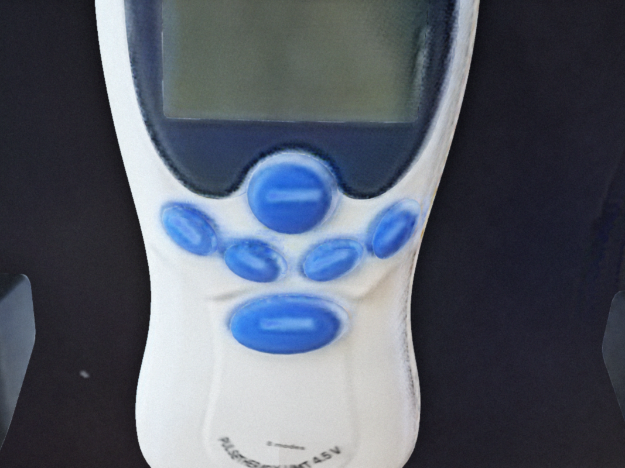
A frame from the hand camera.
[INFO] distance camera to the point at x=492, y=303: 19.2 cm.
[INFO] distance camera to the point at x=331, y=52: 13.6 cm.
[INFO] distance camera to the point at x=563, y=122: 17.3 cm.
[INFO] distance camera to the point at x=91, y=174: 17.3 cm.
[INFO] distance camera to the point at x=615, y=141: 17.5 cm.
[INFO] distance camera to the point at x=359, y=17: 13.4 cm.
